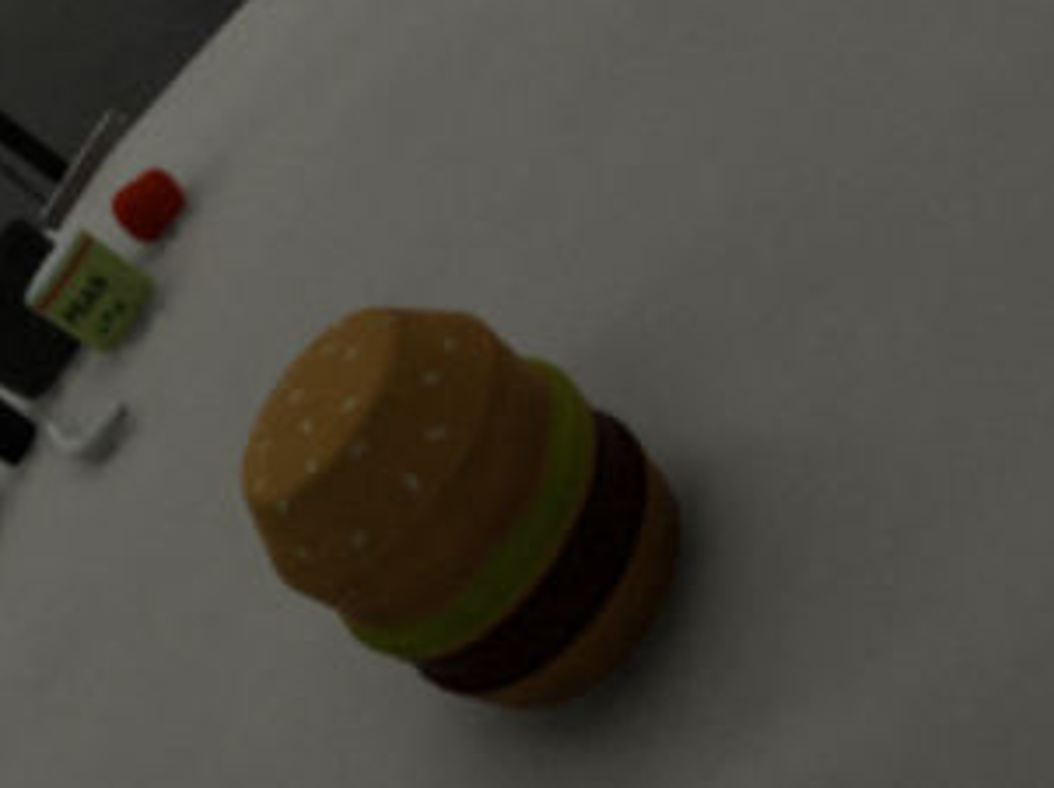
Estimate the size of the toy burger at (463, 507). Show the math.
True size ~ 6.7 cm
Edges: (283, 373), (640, 640)
Size in the image = sqrt((640 - 283)**2 + (640 - 373)**2) = 446 px
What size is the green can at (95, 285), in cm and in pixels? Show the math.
True size ~ 4.5 cm
Edges: (66, 329), (118, 252)
Size in the image = sqrt((118 - 66)**2 + (329 - 252)**2) = 93 px
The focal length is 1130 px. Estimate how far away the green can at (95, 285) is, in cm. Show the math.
Depth = focal length * true size / size in the image = 1130 * 4.5 / 93 = 54.7 cm
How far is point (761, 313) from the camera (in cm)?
19.1
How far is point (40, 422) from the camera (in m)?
0.60
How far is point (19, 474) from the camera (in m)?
0.57
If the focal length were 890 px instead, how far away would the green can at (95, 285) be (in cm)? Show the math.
Depth = focal length * true size / size in the image = 890 * 4.5 / 93 = 43.1 cm
